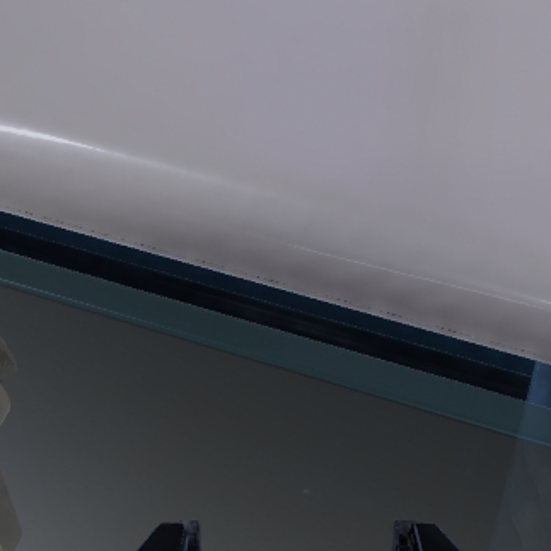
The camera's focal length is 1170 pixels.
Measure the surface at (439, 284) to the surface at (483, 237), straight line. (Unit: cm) It comes to 0.5 centimetres.
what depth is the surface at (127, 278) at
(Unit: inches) Estimated at 10.5 inches.
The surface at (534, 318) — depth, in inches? The camera is 3.7 inches from the surface at (534, 318).
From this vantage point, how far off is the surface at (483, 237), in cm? I'd say 9.5 centimetres.
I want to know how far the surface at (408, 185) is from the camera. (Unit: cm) It's about 9.8 centimetres away.
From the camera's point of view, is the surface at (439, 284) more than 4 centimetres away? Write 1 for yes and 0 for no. 1
